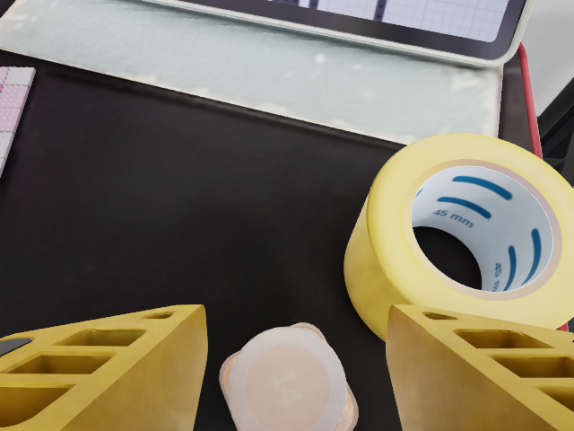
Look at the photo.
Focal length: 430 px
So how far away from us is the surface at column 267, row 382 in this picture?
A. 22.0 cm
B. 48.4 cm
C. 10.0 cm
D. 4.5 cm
C

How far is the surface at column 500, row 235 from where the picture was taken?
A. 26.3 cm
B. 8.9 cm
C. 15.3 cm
C

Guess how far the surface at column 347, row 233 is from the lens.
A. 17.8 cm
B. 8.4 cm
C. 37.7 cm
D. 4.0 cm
A

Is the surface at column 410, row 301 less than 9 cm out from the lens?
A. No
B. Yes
A

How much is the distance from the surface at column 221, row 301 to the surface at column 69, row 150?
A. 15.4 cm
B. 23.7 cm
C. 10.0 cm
C

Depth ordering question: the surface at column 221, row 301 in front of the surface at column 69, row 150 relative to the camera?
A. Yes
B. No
A

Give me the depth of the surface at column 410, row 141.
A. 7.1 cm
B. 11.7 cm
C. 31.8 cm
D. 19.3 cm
D

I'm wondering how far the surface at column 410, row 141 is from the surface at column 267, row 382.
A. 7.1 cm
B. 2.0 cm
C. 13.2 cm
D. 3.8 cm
C

